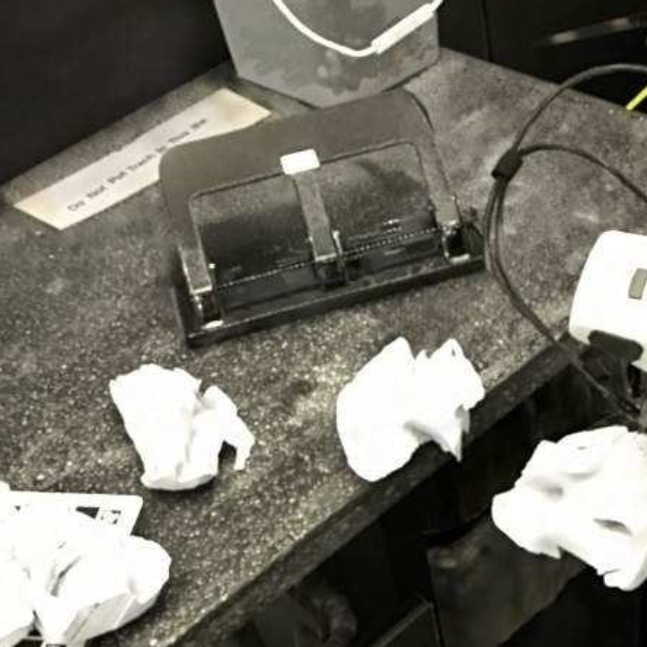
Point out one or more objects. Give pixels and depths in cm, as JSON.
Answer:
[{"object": "crumpled white paper", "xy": [573, 485], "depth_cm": 93.1}]

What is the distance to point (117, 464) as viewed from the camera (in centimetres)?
110.1

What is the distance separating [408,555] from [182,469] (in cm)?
22.8

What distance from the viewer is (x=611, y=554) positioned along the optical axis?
922 mm

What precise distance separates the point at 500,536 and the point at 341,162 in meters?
0.395

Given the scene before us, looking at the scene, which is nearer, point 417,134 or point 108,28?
point 417,134

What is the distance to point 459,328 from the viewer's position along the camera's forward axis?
1.158 m

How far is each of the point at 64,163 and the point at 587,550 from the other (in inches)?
30.77

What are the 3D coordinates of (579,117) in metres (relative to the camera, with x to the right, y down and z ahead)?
(0.250, -0.202, 1.384)

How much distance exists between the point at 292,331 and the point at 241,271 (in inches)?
2.59

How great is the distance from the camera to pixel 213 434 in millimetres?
1075

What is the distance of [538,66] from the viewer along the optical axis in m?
1.986

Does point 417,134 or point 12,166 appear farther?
point 12,166

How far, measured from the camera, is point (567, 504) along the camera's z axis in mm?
933

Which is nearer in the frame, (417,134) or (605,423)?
(417,134)

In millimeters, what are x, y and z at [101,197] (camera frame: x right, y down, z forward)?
(-221, -126, 1417)

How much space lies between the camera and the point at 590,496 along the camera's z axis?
932mm

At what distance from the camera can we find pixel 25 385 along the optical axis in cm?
120.0
